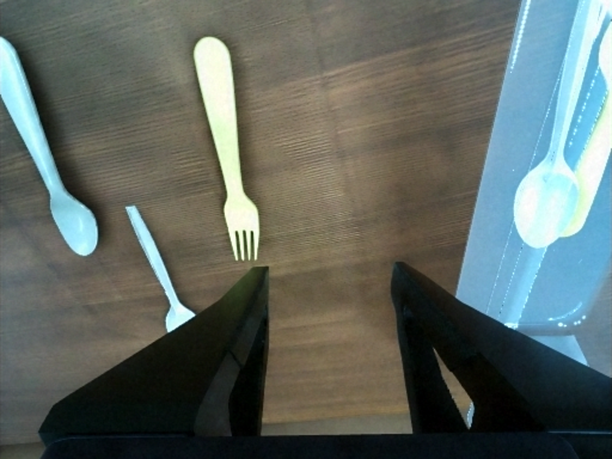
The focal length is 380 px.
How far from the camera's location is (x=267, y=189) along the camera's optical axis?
0.28 meters

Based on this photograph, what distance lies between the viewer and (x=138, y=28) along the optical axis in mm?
223

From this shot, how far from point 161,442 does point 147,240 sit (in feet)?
0.93

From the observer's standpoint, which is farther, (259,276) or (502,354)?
(259,276)

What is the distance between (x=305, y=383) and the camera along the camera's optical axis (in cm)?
41.7

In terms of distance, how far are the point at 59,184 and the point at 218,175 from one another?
11.3 cm

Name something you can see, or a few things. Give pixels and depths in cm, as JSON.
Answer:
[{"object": "yellow fork", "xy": [226, 138], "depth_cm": 24.8}, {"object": "white spoon", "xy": [179, 316], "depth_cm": 36.2}]

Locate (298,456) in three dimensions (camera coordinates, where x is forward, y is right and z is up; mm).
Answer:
(47, -1, -28)

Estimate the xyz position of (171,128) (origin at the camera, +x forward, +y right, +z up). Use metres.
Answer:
(0.257, -0.090, 0.068)

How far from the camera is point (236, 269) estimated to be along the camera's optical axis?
1.074 feet

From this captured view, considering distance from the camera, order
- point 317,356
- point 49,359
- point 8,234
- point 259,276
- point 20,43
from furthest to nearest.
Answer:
point 49,359, point 317,356, point 8,234, point 20,43, point 259,276

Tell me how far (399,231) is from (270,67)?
0.15 m

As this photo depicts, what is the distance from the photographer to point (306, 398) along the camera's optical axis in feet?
1.42

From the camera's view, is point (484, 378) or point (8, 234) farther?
point (8, 234)

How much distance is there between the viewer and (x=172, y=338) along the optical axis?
0.242 ft

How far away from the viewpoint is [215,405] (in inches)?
2.45

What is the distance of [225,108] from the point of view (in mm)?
238
